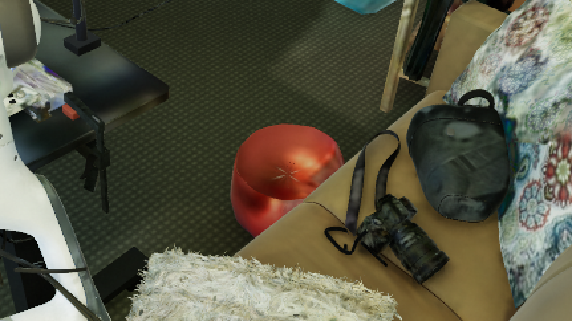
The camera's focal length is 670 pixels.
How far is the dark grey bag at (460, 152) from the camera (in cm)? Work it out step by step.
Physical span ≈ 27.3 cm
Edge pixels: (443, 103), (485, 220)
Apparent span = √((485 - 443)² + (220 - 103)²) = 124 px
Distance from the camera = focal length × physical span / apparent span = 670 × 27.3 / 124 = 147.5 cm
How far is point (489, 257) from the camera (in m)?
1.466
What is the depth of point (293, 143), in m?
2.072
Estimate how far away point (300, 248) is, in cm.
141.0
